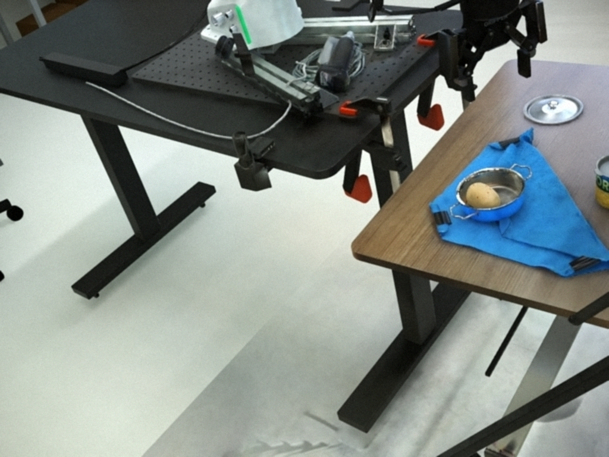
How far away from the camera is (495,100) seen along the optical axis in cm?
133.4

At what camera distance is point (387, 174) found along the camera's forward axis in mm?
1447

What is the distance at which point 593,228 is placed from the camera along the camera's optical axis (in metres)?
1.01

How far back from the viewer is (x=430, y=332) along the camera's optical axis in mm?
1766

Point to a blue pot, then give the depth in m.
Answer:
[496, 177], 1.105 m

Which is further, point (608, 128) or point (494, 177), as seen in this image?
point (608, 128)

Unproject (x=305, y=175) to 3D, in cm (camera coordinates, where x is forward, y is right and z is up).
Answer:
(117.8, 0.1, 8.5)

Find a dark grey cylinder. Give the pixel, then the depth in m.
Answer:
(332, 80), 1.299 m

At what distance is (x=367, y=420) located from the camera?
1.61m

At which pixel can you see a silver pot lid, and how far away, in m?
(542, 110), 1.265 m

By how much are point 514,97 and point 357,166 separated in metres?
0.31

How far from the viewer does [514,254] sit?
99.9 centimetres

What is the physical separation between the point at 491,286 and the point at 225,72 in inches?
30.69

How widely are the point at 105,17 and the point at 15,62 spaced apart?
0.28 m

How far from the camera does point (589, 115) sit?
1232 millimetres

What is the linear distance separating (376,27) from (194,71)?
1.288 feet

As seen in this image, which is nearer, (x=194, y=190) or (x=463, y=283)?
(x=463, y=283)

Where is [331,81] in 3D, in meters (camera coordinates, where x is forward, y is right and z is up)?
(1.301, 0.048, 0.264)

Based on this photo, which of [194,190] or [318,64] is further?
[194,190]

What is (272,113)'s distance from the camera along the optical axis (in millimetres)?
1336
